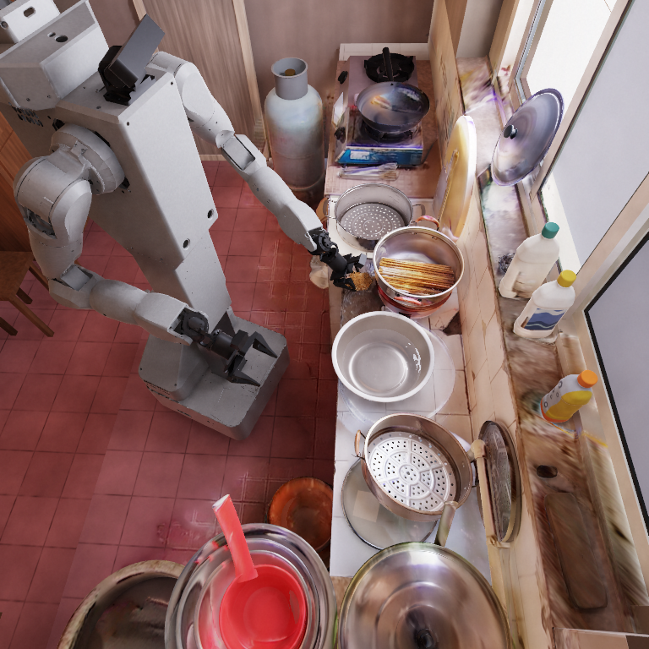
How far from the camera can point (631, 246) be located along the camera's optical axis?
870 mm

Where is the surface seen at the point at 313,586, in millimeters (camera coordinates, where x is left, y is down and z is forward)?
(24, 594, 1034)

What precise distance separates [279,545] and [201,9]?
8.581 ft

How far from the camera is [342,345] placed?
1.46 metres

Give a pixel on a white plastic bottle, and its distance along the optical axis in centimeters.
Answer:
(536, 259), 104.3 centimeters

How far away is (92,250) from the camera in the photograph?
282.2 cm

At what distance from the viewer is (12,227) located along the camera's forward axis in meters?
2.40

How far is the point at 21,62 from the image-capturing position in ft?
2.81

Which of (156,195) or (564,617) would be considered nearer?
(564,617)

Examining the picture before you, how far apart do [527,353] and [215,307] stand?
3.367ft

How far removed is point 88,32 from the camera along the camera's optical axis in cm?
92.6

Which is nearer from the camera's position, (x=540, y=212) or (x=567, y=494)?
(x=567, y=494)

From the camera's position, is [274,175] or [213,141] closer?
[213,141]

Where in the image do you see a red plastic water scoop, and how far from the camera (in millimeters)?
[250, 608], 1096 millimeters

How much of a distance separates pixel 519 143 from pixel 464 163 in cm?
21.3

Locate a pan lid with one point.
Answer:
(513, 159)

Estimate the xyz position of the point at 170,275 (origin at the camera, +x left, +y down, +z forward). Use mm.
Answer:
(457, -144, 1352)

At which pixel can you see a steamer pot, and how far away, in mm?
(438, 432), 1326 mm

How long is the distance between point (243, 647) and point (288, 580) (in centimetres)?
16.5

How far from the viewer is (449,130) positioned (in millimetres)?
1864

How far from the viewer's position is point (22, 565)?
6.276 ft
